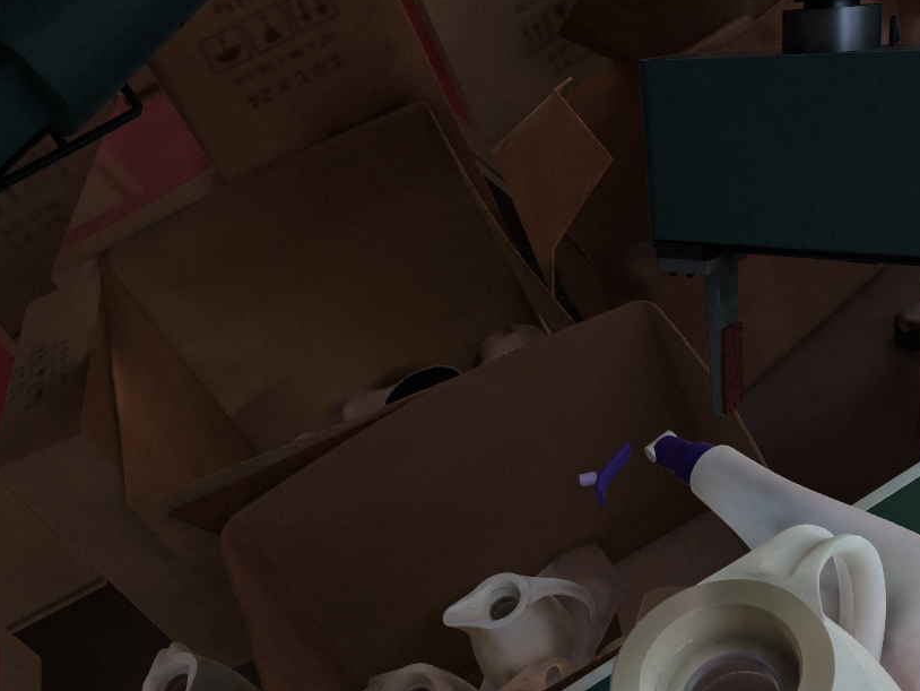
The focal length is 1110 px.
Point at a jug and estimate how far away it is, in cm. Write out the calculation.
Position in the image: (515, 616)
Edge pixels: (474, 656), (574, 582)
Size in the image = √((574 − 474)² + (656 − 582)²) = 124 px
Actual size ≈ 16.8 cm
Depth = focal length × actual size ÷ size in the image = 1110 × 16.8 ÷ 124 = 150.4 cm
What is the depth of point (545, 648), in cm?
147.2
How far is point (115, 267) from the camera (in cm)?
178.8
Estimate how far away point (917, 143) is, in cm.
40.0
